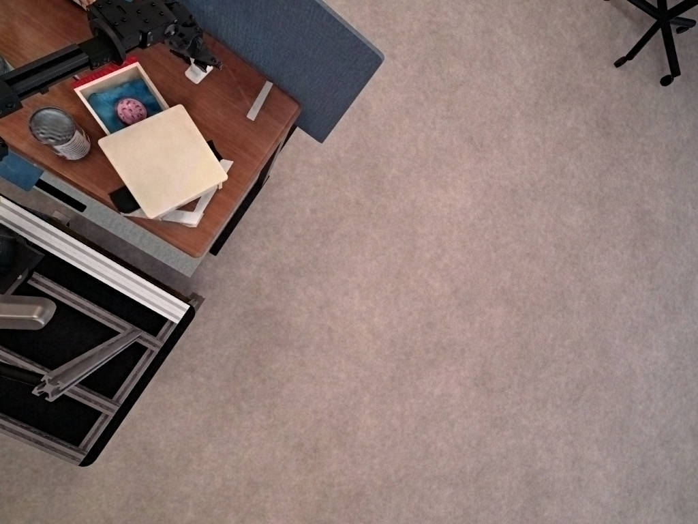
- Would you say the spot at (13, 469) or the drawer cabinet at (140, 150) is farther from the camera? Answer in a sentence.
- The spot at (13, 469) is the more distant one.
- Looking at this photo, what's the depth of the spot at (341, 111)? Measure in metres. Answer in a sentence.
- The depth is 0.77 m.
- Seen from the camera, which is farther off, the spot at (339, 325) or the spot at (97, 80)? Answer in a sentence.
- The more distant is the spot at (339, 325).
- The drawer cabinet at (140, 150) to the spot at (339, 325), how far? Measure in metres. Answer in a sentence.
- They're about 1.04 m apart.
